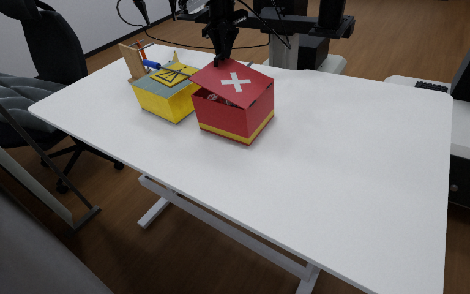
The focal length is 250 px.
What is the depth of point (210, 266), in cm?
112.8
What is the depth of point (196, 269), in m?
1.125
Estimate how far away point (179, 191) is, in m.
0.541
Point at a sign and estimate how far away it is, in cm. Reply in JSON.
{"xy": [167, 75], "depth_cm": 71.7}
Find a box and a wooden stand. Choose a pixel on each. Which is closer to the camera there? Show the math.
Box: pixel (250, 86), depth ≈ 57.6 cm
Wooden stand: pixel (136, 72), depth ≈ 87.9 cm
Depths: 57.6 < 87.9
Closer to the camera: box
